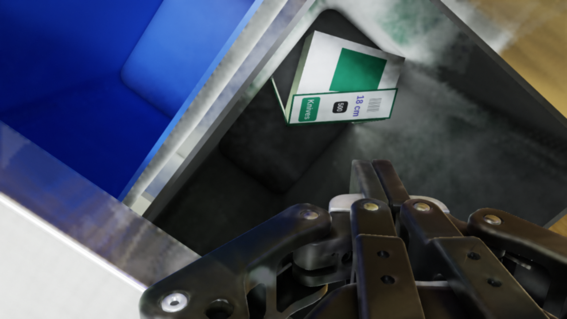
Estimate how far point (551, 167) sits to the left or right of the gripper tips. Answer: 6.5 in to the right or so.
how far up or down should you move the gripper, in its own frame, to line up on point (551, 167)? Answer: The gripper's vertical error to point (551, 167), expressed in its own frame, is 2.1 in down.
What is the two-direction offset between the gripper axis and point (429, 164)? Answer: Aligning the claw with point (429, 164) in the tool frame takes 4.9 in to the right and 4.5 in down.
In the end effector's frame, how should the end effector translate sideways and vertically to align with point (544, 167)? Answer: You'd move 6.4 in to the right and 2.2 in down.
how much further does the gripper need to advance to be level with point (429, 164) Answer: 11.1 in along the approach axis.
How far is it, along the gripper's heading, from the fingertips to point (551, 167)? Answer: Estimated 5.5 in.
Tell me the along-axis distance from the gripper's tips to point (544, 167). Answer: Point (544, 167) is 5.7 in ahead.
